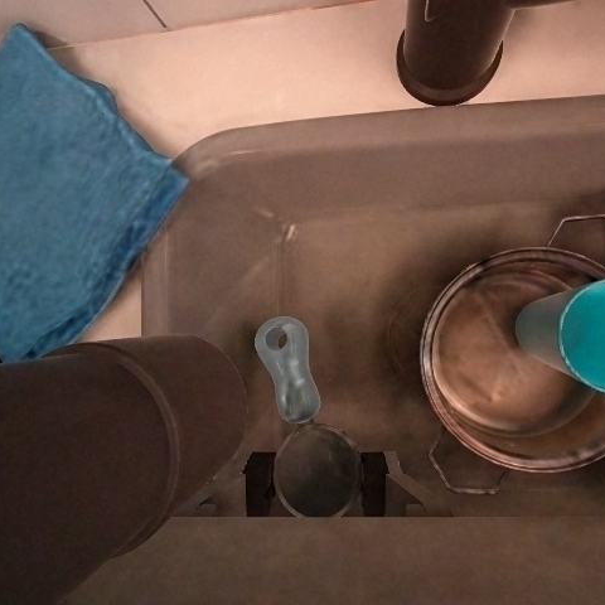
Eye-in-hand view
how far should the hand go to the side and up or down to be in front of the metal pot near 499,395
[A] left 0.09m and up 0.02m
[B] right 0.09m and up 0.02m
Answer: B
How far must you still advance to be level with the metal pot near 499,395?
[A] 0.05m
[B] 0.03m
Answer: B
